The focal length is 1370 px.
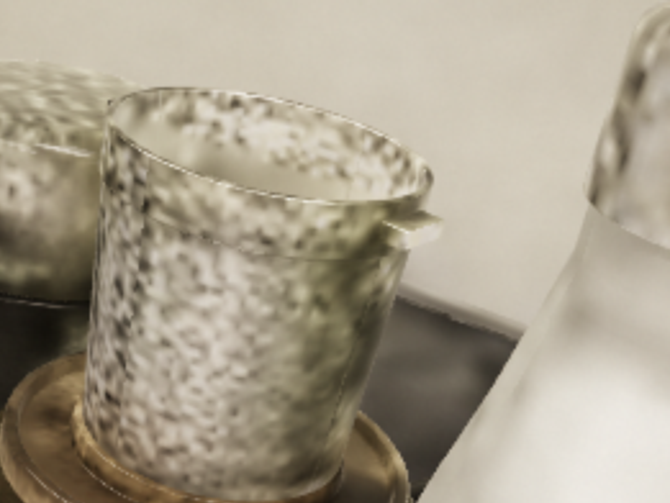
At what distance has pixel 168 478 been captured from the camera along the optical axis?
1.038 feet

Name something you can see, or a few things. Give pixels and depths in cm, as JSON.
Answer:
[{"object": "bottle", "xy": [640, 386], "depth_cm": 20.6}]

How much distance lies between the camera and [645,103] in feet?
0.661

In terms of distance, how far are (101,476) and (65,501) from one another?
1.7 cm

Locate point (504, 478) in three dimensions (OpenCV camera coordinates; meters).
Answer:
(0.026, 0.036, 0.218)

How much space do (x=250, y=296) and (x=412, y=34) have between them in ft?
0.754

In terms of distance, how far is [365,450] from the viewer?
0.370m

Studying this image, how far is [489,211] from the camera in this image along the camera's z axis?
509mm

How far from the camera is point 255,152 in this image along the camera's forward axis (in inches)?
14.12

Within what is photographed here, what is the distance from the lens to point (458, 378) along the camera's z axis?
0.509 meters

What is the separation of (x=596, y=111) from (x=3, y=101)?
0.208 metres

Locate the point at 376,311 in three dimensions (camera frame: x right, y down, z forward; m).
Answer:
(0.009, 0.014, 0.315)

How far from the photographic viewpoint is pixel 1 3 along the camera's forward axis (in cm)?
56.9

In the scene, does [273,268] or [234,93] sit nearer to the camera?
[273,268]

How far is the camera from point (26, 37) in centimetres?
56.8

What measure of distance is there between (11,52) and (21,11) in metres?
0.018

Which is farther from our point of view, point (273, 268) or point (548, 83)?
point (548, 83)
